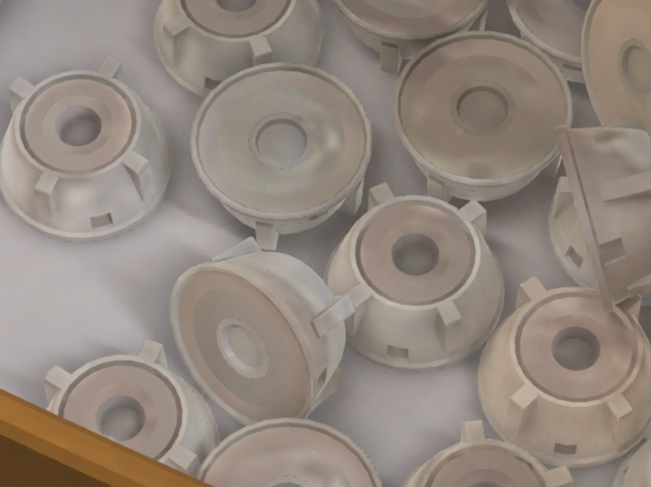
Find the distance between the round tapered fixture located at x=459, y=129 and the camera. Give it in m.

0.529 m

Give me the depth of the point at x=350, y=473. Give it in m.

0.492 m

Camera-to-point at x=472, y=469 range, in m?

0.491 m

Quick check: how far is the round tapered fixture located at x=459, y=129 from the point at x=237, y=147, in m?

0.047 m

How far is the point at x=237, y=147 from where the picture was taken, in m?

0.527 m

